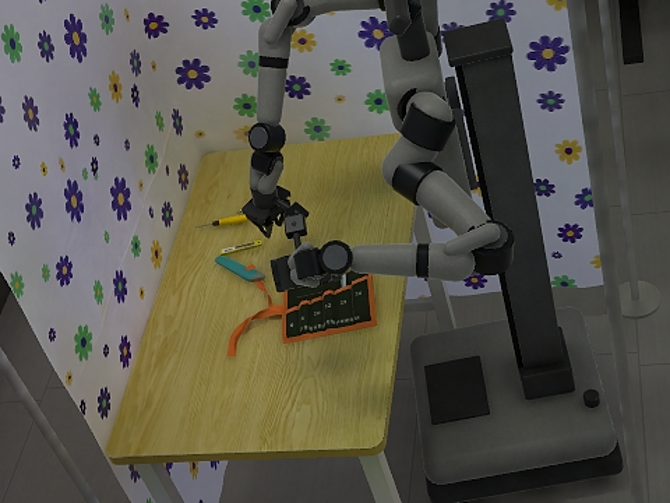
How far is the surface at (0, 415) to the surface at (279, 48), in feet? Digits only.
5.8

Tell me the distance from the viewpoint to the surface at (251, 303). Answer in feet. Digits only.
8.9

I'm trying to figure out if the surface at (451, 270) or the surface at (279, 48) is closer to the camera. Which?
surface at (451, 270)

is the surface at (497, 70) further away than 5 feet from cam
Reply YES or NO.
YES

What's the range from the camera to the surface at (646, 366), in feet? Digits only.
10.6

